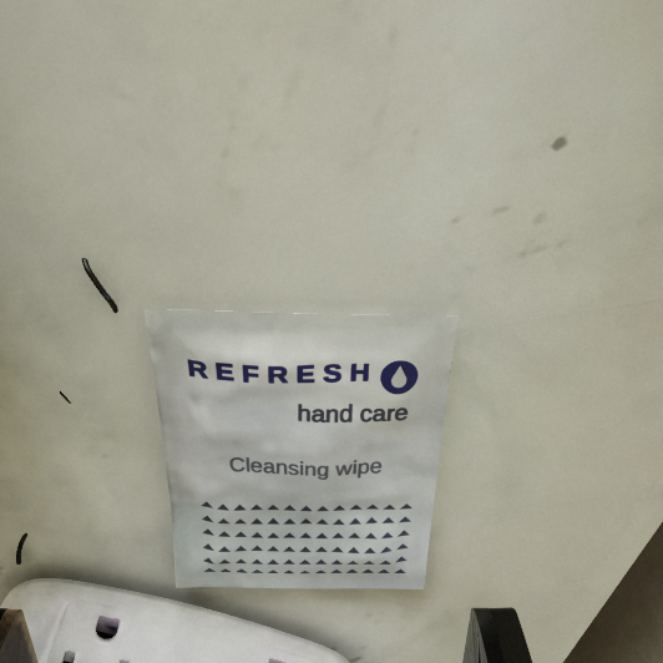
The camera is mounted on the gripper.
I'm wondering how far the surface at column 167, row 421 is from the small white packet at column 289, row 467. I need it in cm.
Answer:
3 cm
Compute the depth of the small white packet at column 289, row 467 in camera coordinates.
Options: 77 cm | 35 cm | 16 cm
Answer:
16 cm
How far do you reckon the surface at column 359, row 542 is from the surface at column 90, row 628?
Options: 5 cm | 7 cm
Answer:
7 cm
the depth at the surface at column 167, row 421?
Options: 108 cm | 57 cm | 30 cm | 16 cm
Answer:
16 cm
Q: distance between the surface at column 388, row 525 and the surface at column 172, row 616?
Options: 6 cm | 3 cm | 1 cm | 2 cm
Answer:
6 cm
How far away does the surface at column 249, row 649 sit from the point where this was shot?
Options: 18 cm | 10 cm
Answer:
18 cm
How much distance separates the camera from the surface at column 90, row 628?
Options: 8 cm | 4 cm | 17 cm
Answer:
17 cm
